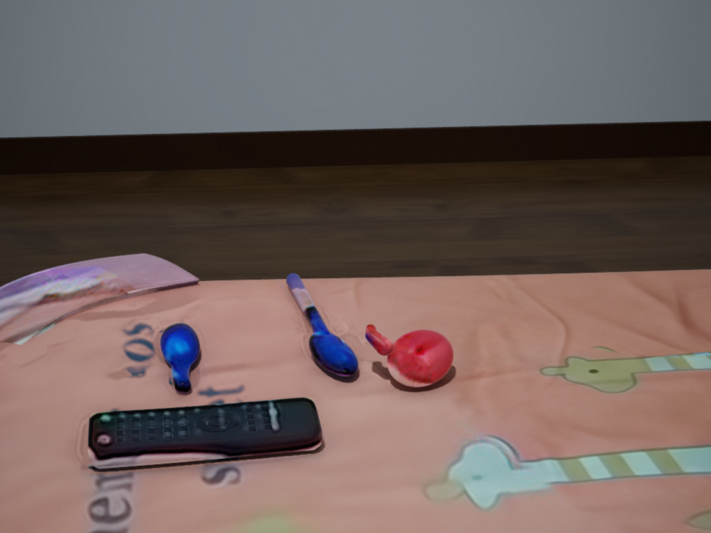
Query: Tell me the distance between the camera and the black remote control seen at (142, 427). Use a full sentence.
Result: The picture puts the black remote control seen at (142, 427) at a depth of 104.2cm.
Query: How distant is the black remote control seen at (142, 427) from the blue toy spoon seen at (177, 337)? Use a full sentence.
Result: Going straight from the blue toy spoon seen at (177, 337) to the black remote control seen at (142, 427) covers 13.1cm.
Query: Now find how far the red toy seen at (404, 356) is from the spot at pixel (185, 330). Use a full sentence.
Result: The distance separating the spot at pixel (185, 330) and the red toy seen at (404, 356) is roughly 19.1cm.
